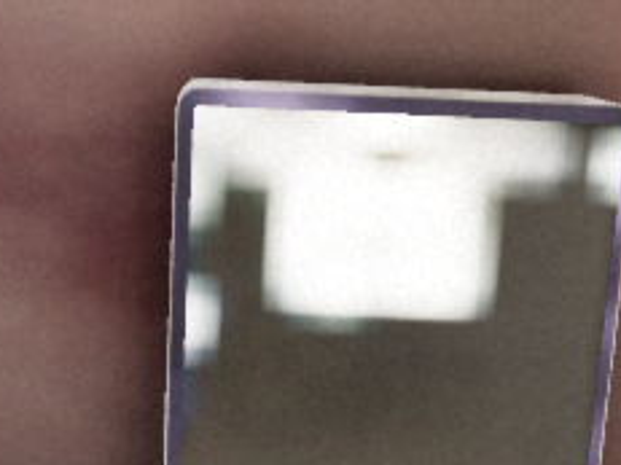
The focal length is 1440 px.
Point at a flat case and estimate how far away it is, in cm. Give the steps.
Location: (407, 423)
Opposite edges: (164, 425), (601, 440)
Span in pixels = √((601 − 164)² + (440 − 425)²) = 437 px
Physical span ≈ 5.1 cm
Depth = focal length × physical span ÷ span in pixels = 1440 × 5.1 ÷ 437 = 16.8 cm
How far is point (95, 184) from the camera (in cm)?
18.1
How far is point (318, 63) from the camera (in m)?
0.177
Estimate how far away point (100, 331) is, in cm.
18.6
